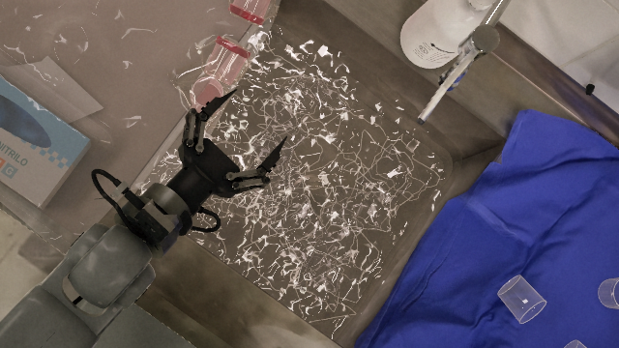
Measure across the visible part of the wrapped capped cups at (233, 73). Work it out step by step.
Real span ≈ 3.7 cm
Edges: (223, 77), (248, 69)
Span in pixels = √((248 − 223)² + (77 − 69)²) = 26 px
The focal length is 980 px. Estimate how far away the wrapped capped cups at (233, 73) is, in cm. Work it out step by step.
Distance = focal length × real span / span in pixels = 980 × 3.7 / 26 = 139.5 cm
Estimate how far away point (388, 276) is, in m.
1.57
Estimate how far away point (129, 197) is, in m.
1.11
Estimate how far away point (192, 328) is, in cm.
132.4
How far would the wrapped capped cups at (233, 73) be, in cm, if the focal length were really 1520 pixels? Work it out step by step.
Distance = focal length × real span / span in pixels = 1520 × 3.7 / 26 = 216.3 cm
